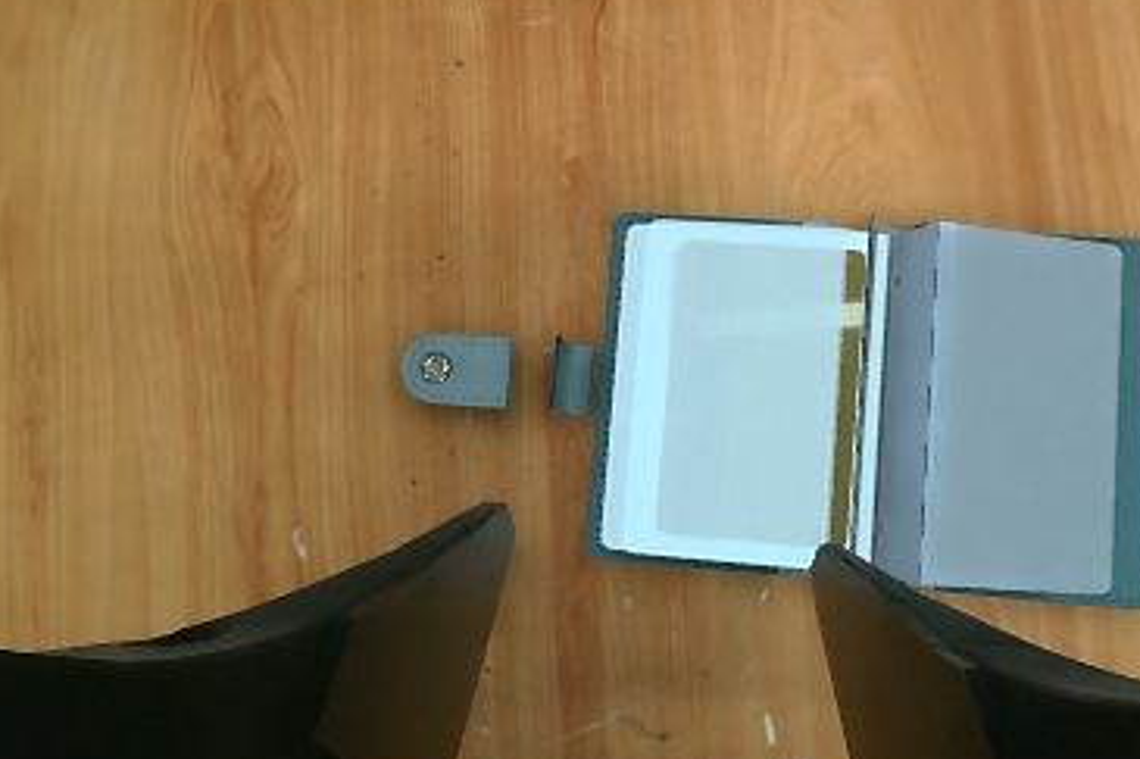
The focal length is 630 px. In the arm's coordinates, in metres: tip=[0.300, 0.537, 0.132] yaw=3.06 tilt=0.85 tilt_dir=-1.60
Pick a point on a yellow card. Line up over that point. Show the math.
Yellow card: at (847, 348)
Spot straight below the gripper: (669, 511)
Error right in the image ~ 0.049 m
Error up in the image ~ 0.047 m
Image right, in the arm's axes = (cos(yaw), sin(yaw)) = (cos(3.06), sin(3.06)) = (-0.997, 0.082)
Image up, in the arm's axes = (-sin(yaw), cos(yaw)) = (-0.082, -0.997)
Move = error right * image right + error up * image up = 0.049 * (-0.997, 0.082) + 0.047 * (-0.082, -0.997) = (-0.053, -0.043) m
New position = tip + move = (0.300, 0.537) + (-0.053, -0.043) = (0.247, 0.494) m
Distance to move = sqrt((-0.053)**2 + (-0.043)**2) = 0.068 m
Lined up to begin with (within 0.02 m)? 0.068 >= 0.02, so no
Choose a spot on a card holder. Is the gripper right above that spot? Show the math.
Card holder: at (1054, 463)
Spot straight below the gripper: (669, 511)
Error right in the image ~ 0.104 m
Error up in the image ~ 0.016 m
Image right, in the arm's axes = (cos(yaw), sin(yaw)) = (cos(3.06), sin(3.06)) = (-0.997, 0.082)
Image up, in the arm's axes = (-sin(yaw), cos(yaw)) = (-0.082, -0.997)
Move = error right * image right + error up * image up = 0.104 * (-0.997, 0.082) + 0.016 * (-0.082, -0.997) = (-0.105, -0.007) m
New position = tip + move = (0.300, 0.537) + (-0.105, -0.007) = (0.195, 0.530) m
Distance to move = sqrt((-0.105)**2 + (-0.007)**2) = 0.105 m
Lined up (within 0.02 m)? 0.105 >= 0.02, so no
